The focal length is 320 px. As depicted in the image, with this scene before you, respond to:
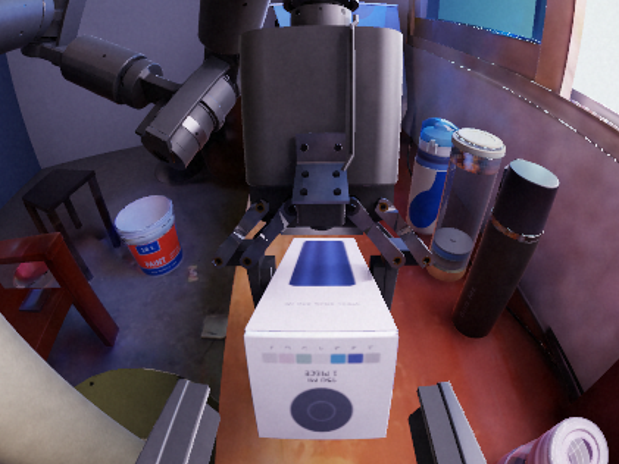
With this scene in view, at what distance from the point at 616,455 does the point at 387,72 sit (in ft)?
1.381

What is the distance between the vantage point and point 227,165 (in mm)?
1915

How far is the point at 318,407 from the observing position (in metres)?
0.140

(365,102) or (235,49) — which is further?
(235,49)

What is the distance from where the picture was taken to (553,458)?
5.77 inches

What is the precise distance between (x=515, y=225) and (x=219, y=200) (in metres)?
1.866

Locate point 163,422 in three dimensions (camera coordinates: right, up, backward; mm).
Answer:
(-49, -62, -86)

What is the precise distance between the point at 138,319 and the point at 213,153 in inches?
42.35

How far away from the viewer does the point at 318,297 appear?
7.03 inches

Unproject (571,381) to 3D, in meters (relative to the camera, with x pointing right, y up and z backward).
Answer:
(0.349, -0.195, -0.298)

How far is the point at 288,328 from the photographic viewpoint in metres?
0.140

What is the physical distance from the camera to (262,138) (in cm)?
17.7

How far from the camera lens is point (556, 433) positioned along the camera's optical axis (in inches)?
6.36

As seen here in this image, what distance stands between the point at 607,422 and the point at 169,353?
50.66 inches

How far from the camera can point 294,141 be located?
17.6 cm

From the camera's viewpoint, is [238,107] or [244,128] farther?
[238,107]

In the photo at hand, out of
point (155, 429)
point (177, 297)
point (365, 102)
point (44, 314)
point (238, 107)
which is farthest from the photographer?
point (238, 107)
